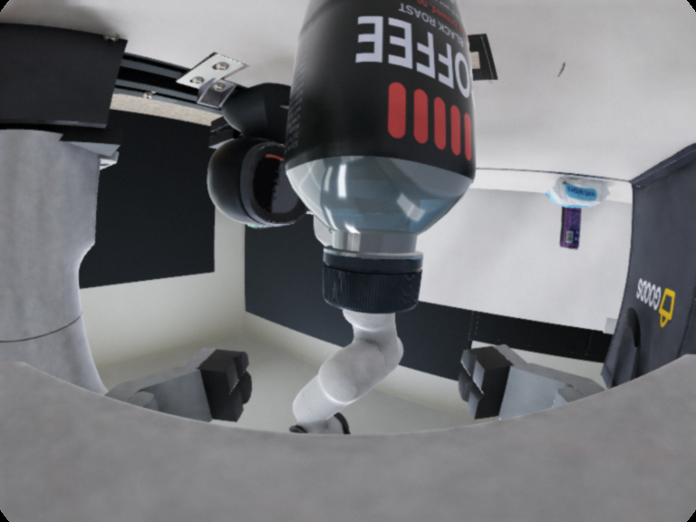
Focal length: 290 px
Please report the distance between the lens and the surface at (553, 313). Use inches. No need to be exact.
29
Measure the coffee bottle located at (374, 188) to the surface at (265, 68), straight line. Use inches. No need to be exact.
8
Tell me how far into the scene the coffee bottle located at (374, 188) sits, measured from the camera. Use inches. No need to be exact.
3
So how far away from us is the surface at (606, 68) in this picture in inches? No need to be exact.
5
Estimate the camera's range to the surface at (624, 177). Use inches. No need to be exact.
14
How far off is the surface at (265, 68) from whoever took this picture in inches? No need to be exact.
8
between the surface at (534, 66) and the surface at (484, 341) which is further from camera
surface at (484, 341)
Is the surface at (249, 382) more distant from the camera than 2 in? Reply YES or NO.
YES
